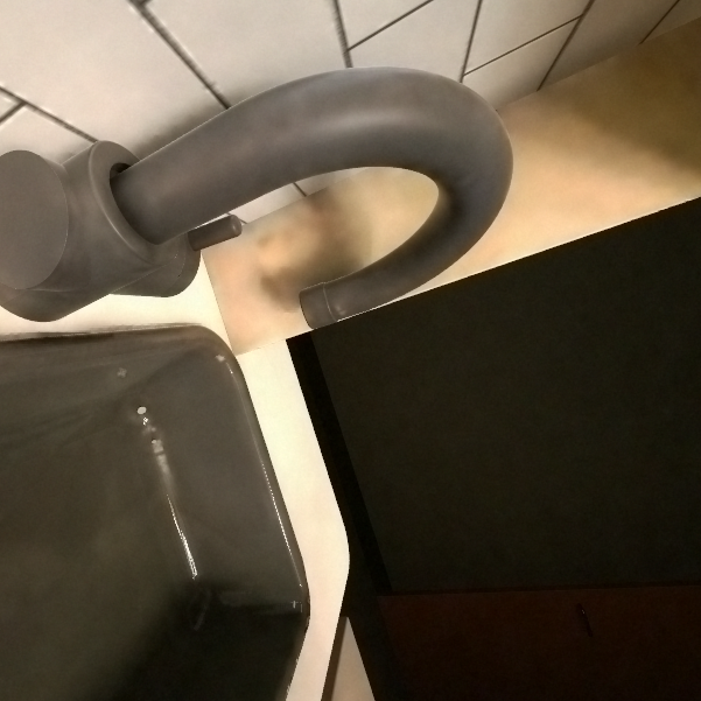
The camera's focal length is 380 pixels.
<question>does the faucet @ (36, 270) exceed 200 mm in distance from the camera
Write 1 for yes and 0 for no.</question>
<answer>0</answer>
<question>So how far away from us is the tap spout @ (187, 181) in this picture?</question>
<answer>80 mm</answer>
<question>What's the range from the camera to pixel (444, 99)?</question>
<answer>91 mm</answer>
<question>From the viewpoint of this shot, is pixel (46, 415) under 76 mm away? Write 1 for yes and 0 for no.</question>
<answer>0</answer>
<question>How far into the scene is pixel (271, 443), counting from the camera?</question>
<answer>242 mm</answer>
<question>Give me the range from the camera to pixel (468, 155).</question>
<answer>103 mm</answer>
